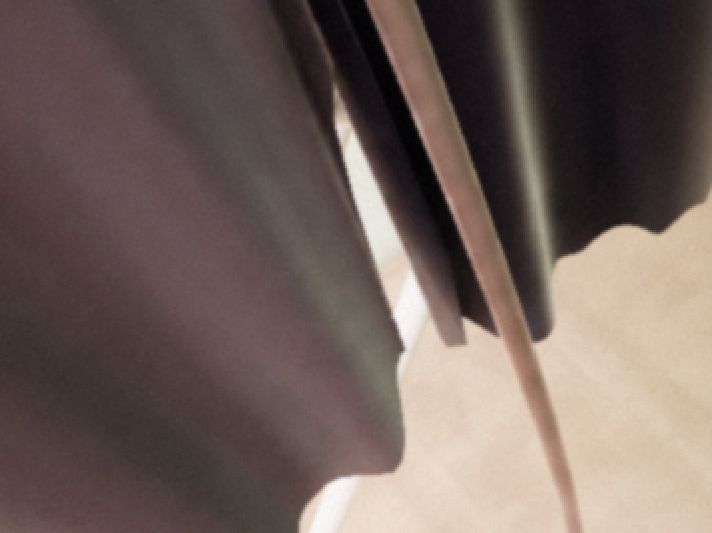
more distant of the iron cord near <436, 111> / the point at <498, 189>:
the point at <498, 189>
the point at <333, 217> farther than the point at <217, 341> by:
0.9 inches
farther from viewpoint the point at <430, 247> vs the point at <99, 147>:
the point at <430, 247>
farther from lens, the point at <327, 67> or the point at <297, 495>:
the point at <297, 495>
